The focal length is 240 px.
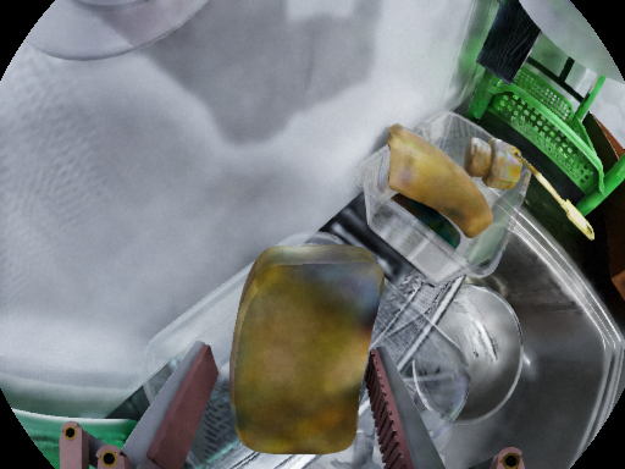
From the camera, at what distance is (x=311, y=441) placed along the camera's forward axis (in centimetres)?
8.0

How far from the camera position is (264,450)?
8.1cm

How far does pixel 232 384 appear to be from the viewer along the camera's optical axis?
81mm

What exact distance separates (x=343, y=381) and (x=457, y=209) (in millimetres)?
140

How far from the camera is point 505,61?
138 mm

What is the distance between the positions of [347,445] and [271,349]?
0.221 feet

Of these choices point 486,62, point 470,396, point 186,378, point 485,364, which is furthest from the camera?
point 485,364

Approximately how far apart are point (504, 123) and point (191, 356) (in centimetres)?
53.3

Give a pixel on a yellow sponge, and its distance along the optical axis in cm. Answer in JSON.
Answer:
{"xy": [287, 307], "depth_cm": 7.8}

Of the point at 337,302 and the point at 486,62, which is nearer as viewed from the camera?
the point at 337,302

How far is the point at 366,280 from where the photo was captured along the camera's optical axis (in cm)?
7.8

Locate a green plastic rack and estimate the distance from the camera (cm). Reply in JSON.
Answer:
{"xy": [509, 95], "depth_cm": 22.5}

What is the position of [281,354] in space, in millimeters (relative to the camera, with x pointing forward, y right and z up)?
(79, -11, -43)

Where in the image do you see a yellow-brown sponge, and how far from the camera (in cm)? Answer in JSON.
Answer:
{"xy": [422, 180], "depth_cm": 14.8}

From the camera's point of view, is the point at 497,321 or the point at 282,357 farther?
the point at 497,321

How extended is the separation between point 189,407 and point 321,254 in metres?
0.076

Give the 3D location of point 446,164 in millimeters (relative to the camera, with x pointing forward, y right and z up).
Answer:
(142, 92, 48)

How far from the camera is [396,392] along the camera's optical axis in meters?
0.065

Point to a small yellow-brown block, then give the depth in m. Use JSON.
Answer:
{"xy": [497, 171], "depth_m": 0.156}

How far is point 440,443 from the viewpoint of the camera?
0.216 meters

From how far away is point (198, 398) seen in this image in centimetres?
7.0
